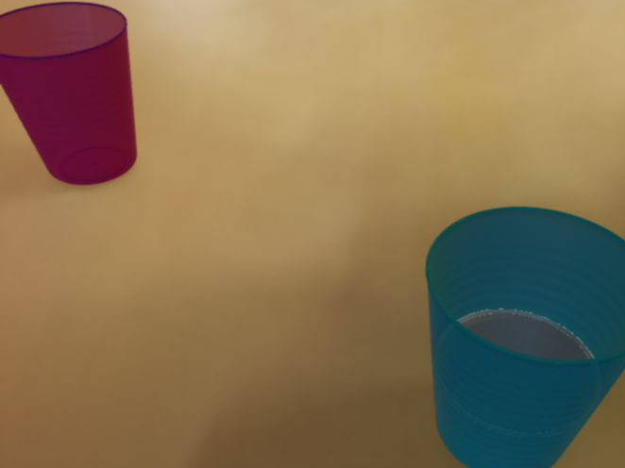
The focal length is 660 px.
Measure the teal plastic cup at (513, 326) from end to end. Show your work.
Actual span ~ 9.4 cm
Edge pixels: (438, 429), (591, 221)
Span in pixels = sqrt((591 - 438)**2 + (429 - 221)**2) = 258 px
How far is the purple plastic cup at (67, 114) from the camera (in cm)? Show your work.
Actual span ~ 10.3 cm
Edge pixels: (59, 2), (73, 184)
Span in pixels = sqrt((73 - 59)**2 + (184 - 2)**2) = 183 px
Distance from the camera = focal length * actual span / span in pixels = 660 * 10.3 / 183 = 37.1 cm
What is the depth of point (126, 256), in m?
0.342
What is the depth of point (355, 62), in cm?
51.8
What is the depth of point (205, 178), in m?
0.395
